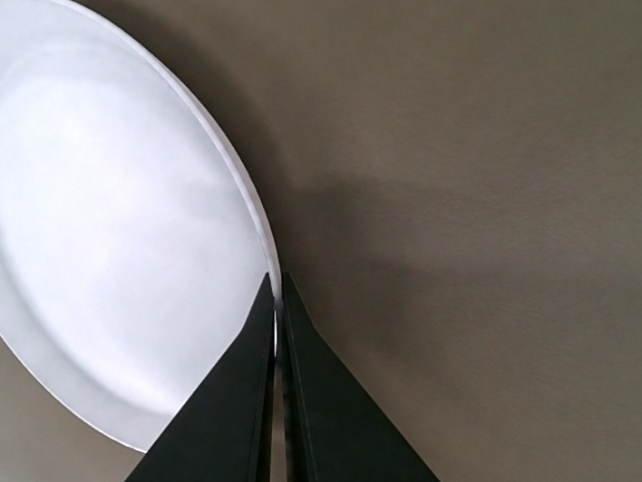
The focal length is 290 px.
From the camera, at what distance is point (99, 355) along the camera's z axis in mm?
137

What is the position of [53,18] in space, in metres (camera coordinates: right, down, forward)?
(-0.081, -0.067, 0.075)

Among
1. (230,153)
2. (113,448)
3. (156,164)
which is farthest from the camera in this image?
(113,448)

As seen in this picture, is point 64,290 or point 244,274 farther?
point 64,290

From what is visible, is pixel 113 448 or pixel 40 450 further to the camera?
pixel 40 450

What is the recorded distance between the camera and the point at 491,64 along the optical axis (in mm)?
71

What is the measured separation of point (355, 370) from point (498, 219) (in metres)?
0.066

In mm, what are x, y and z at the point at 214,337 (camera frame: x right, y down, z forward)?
(-44, 39, 110)

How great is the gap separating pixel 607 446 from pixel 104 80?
7.29 inches

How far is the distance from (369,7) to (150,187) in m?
0.084

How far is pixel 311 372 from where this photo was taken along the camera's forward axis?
0.055 m

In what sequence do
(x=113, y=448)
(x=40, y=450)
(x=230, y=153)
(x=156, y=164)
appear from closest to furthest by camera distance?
(x=230, y=153)
(x=156, y=164)
(x=113, y=448)
(x=40, y=450)

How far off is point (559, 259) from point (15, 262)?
23.0cm

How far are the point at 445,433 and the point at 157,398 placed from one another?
129 millimetres

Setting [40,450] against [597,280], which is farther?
[40,450]

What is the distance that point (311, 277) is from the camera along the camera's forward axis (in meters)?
0.098

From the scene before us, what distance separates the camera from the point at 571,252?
0.261 feet

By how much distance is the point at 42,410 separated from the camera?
0.635 feet

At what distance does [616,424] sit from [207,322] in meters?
0.125

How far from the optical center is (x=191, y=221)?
3.74 inches

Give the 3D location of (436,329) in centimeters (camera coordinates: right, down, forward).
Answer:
(3.3, 2.7, 9.4)

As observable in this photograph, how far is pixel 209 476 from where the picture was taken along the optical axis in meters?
0.036

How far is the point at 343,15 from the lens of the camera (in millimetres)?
73
